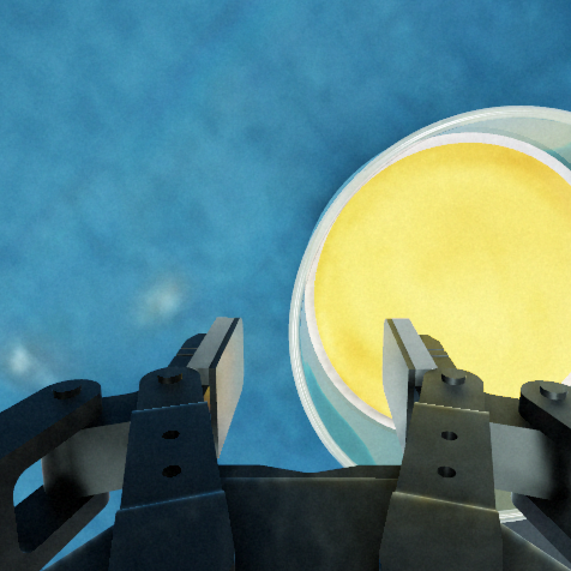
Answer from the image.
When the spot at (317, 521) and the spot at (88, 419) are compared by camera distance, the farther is the spot at (88, 419).
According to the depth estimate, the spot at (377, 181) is 7.1 inches from the camera.
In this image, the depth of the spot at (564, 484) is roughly 3.9 inches.
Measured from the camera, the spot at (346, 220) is 7.3 inches away.
